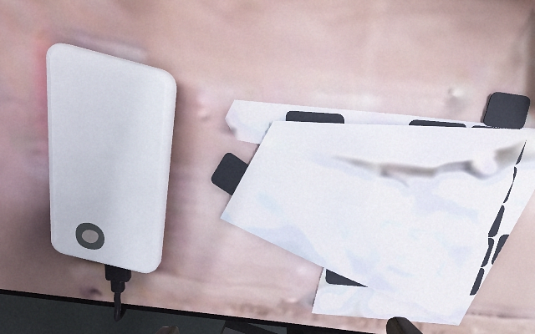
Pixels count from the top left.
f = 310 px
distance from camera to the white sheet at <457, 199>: 22.3 centimetres.
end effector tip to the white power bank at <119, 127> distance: 16.8 centimetres.
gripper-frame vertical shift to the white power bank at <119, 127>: 2.5 centimetres up.
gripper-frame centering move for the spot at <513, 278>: 18.8 centimetres right, 9.5 centimetres down.
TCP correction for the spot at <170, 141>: 7.2 centimetres left, 1.4 centimetres up.
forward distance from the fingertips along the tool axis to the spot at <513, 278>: 12.4 centimetres.
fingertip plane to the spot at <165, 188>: 13.1 centimetres.
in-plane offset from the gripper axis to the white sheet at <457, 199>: 13.1 centimetres right, 2.7 centimetres down.
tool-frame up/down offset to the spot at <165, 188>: 2.0 centimetres down.
